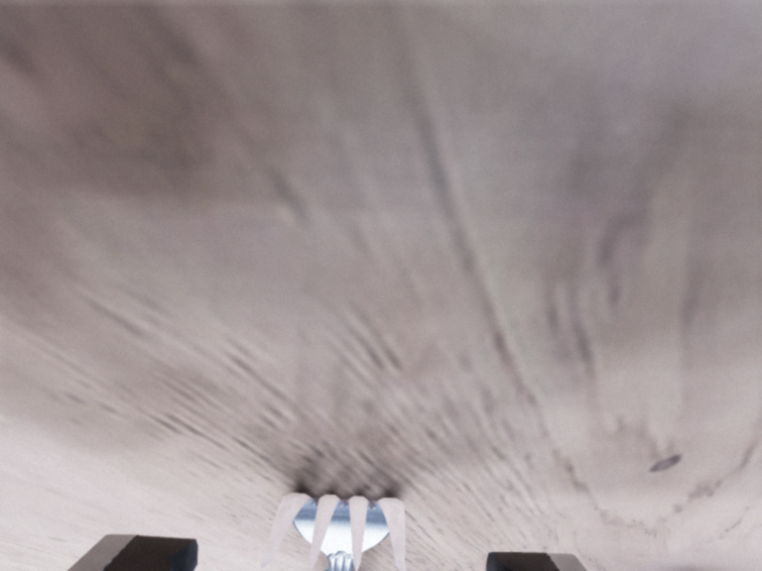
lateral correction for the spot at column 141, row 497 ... 5 centimeters left.
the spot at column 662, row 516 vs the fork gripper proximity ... The fork.
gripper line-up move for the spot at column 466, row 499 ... 3 centimeters right and 0 centimeters up.
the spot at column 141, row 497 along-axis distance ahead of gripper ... 3 centimeters.
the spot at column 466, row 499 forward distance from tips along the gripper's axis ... 2 centimeters.
